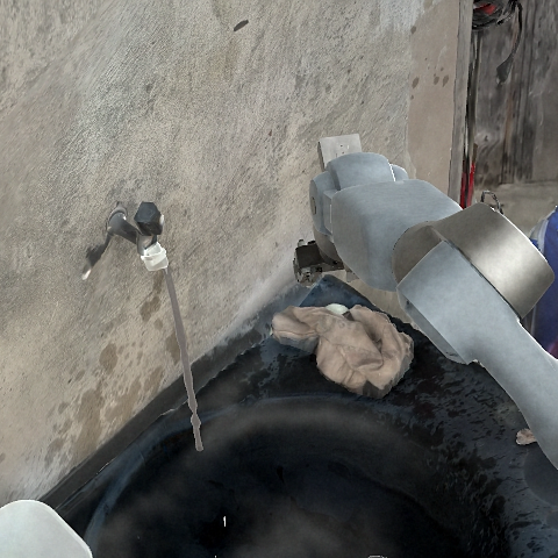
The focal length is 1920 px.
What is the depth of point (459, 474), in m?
2.132
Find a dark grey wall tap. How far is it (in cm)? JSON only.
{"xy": [114, 229], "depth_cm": 192.2}
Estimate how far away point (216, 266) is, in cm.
213.3
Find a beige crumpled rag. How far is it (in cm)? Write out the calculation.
Pixel: (365, 353)
Endpoints: (318, 371), (367, 308)
Apparent size = √((367 − 318)² + (371 − 308)²) = 80 px
Physical size ≈ 9.4 cm
Depth = focal length × physical size ÷ apparent size = 1920 × 9.4 ÷ 80 = 225.6 cm
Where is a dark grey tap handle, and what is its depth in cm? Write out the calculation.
Pixel: (154, 223)
Endpoints: (148, 201), (148, 234)
Apparent size = 234 − 201 = 33 px
Physical size ≈ 3.2 cm
Depth = focal length × physical size ÷ apparent size = 1920 × 3.2 ÷ 33 = 186.2 cm
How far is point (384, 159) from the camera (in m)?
1.901
